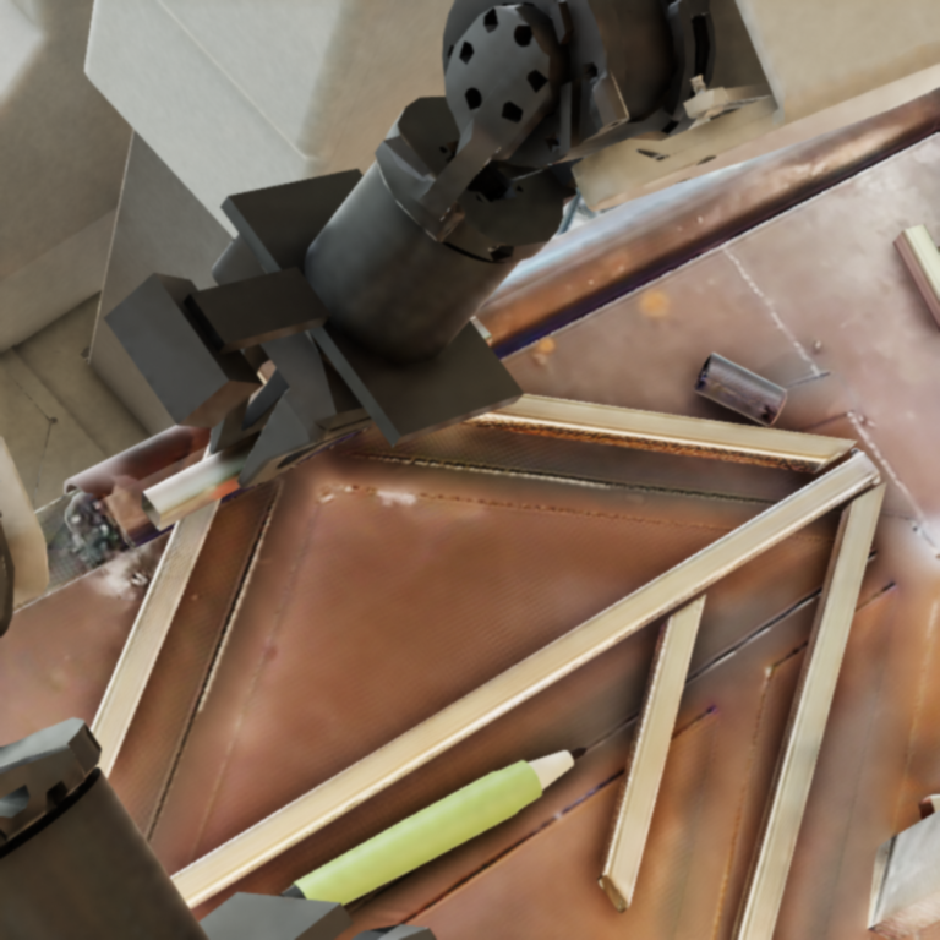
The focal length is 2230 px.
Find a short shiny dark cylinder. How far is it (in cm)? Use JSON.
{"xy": [714, 384], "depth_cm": 89.9}
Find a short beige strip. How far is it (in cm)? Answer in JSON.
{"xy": [652, 711], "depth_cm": 83.5}
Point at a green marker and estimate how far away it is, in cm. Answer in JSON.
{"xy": [377, 864], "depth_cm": 78.1}
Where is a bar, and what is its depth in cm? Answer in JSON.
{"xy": [222, 475], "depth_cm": 80.4}
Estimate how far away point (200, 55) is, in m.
1.022
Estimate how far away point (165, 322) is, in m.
0.676
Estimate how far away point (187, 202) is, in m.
1.170
